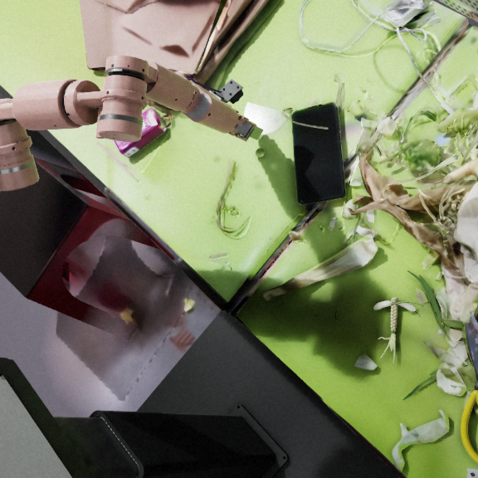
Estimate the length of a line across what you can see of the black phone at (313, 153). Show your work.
Real size ~ 8.0 cm
Endpoints: (293, 155), (341, 151)
Size in the image = sqrt((341 - 293)**2 + (155 - 151)**2) = 48 px
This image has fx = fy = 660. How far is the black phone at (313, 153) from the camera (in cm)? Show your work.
Distance from the camera = focal length * real size / size in the image = 660 * 8.0 / 48 = 110.0 cm
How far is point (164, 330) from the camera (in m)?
2.127
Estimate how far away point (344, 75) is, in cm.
111.4
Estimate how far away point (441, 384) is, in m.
0.928
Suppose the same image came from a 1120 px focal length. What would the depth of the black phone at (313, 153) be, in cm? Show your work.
Distance from the camera = focal length * real size / size in the image = 1120 * 8.0 / 48 = 186.7 cm
